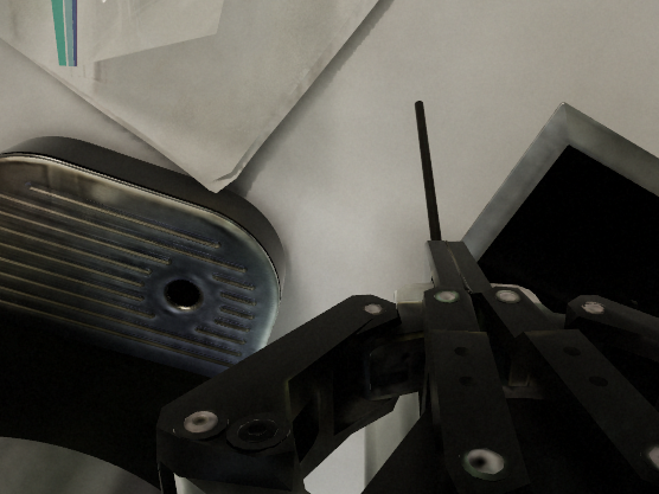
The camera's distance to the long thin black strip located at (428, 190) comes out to 18.8 cm.
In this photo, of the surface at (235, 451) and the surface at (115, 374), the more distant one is the surface at (115, 374).
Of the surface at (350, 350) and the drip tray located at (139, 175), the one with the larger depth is the drip tray located at (139, 175).
